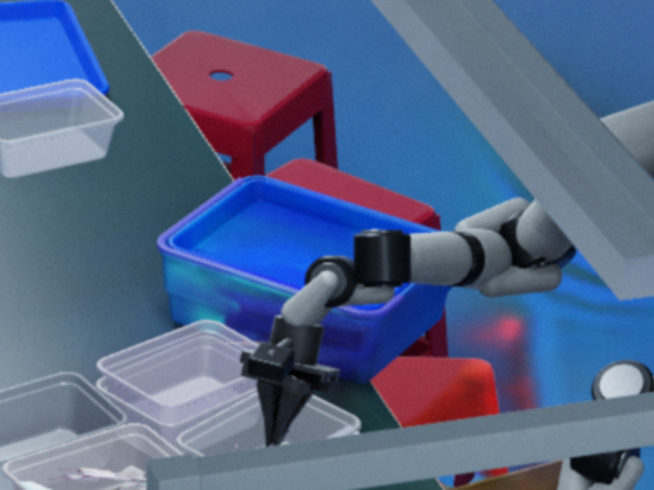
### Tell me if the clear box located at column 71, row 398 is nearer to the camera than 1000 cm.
yes

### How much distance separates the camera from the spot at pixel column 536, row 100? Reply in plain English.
The camera is 300 cm from the spot at pixel column 536, row 100.

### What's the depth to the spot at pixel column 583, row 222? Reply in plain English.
Looks like 286 cm.

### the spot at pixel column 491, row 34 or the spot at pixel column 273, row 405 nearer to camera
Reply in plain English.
The spot at pixel column 491, row 34 is in front.

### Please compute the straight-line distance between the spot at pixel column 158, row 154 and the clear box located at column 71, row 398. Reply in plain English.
Just about 71 cm.

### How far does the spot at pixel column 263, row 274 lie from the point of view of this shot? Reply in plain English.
It's roughly 424 cm from the lens.

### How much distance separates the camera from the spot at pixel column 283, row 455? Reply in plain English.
Around 240 cm.

